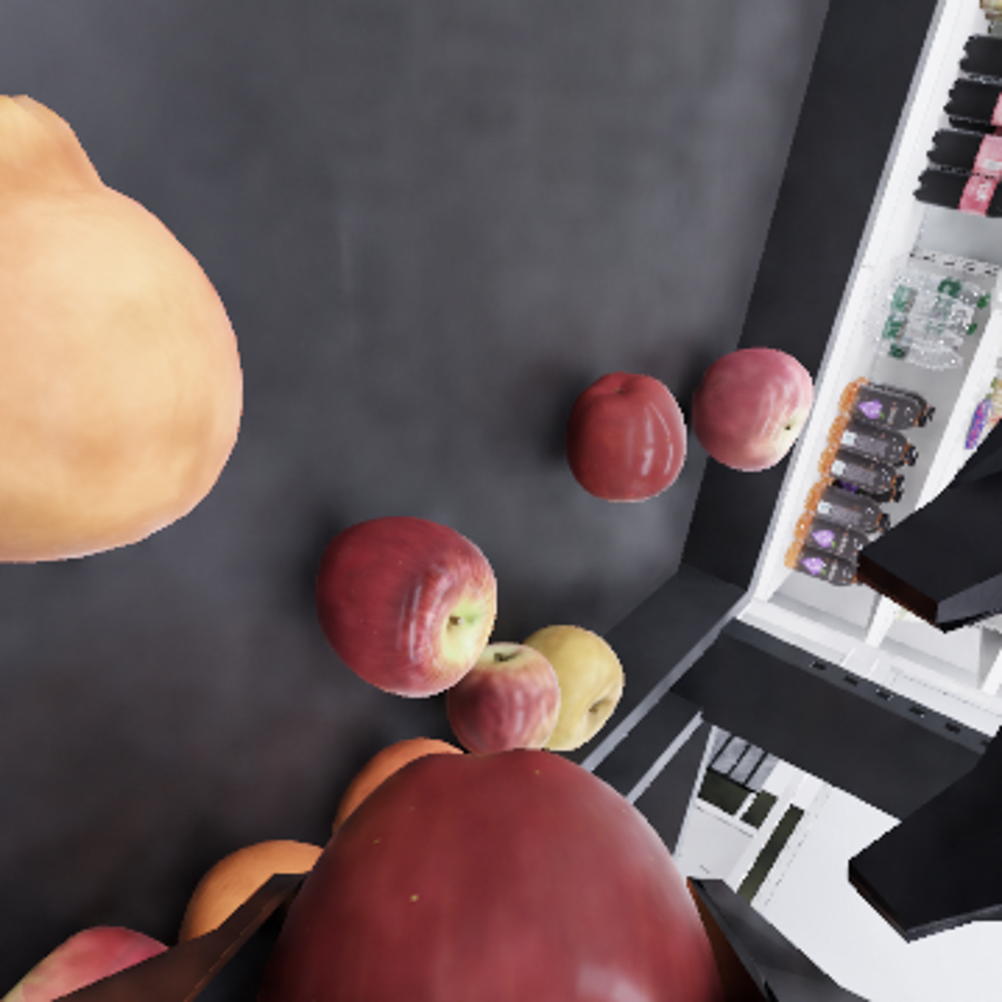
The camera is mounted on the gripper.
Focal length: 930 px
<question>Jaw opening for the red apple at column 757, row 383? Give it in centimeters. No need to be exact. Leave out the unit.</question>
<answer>9</answer>
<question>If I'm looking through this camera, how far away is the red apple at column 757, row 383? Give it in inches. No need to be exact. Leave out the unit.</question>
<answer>27</answer>
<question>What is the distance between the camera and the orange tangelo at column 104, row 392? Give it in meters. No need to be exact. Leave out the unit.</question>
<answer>0.19</answer>
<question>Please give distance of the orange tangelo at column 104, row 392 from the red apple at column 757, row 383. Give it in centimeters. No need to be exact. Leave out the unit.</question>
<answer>58</answer>
